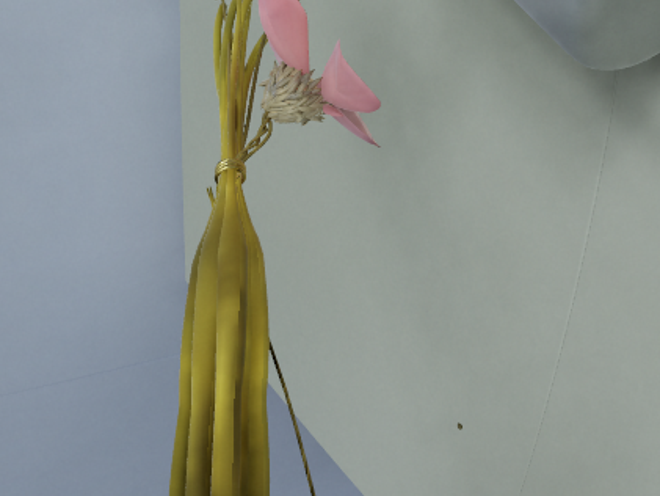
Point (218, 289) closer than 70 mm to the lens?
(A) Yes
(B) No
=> B
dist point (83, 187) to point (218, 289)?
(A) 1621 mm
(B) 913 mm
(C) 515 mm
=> C
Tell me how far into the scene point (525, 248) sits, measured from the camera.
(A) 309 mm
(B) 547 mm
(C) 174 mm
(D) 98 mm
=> A
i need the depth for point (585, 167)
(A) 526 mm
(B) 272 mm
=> B
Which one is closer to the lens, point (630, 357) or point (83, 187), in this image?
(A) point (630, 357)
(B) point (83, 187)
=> A
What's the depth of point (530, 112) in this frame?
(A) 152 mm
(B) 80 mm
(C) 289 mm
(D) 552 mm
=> C
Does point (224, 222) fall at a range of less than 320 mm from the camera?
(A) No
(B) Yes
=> B
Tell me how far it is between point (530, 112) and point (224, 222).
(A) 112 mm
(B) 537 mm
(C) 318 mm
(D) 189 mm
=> D
